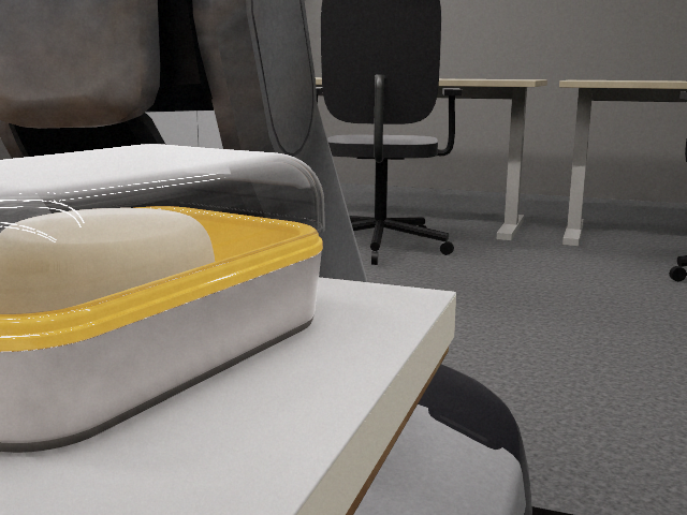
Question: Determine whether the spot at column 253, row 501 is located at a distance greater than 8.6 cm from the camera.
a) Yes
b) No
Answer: a

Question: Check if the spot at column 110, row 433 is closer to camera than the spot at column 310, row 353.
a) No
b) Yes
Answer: b

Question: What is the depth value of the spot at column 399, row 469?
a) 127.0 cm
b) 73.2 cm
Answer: b

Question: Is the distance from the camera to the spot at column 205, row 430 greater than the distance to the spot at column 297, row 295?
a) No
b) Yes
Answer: a

